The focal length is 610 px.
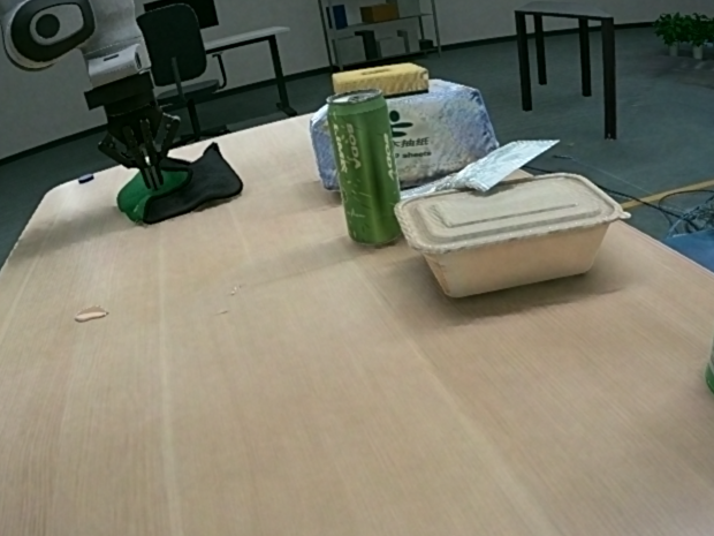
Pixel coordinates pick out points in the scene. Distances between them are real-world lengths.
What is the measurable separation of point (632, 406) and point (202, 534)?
26.6cm

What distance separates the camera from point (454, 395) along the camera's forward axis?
380mm

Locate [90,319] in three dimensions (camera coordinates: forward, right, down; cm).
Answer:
(56.0, -26.5, 5.0)

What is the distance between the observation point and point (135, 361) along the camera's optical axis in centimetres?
47.9

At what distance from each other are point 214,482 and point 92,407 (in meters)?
0.148

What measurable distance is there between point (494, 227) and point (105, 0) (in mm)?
586

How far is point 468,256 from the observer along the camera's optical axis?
45.1 centimetres

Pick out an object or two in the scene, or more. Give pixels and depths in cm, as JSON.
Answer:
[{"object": "beige lidded food box", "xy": [518, 261], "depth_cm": 46.3}, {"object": "green drink can", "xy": [366, 119], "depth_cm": 53.8}, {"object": "snack bag", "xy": [488, 171], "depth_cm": 53.4}, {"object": "black cloth", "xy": [213, 175], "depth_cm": 84.0}]

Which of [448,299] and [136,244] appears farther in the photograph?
[136,244]

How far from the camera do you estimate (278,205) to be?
0.755 m

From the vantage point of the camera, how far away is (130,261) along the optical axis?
67.9 cm

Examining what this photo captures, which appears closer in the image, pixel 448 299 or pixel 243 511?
pixel 243 511

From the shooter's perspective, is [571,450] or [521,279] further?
[521,279]

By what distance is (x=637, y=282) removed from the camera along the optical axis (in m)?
0.461

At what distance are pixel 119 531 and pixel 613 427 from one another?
0.977 feet

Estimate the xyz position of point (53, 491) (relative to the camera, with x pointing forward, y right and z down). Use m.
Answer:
(0.347, -0.202, 0.146)

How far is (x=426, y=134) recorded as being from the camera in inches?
27.62

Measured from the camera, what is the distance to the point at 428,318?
46.7 cm
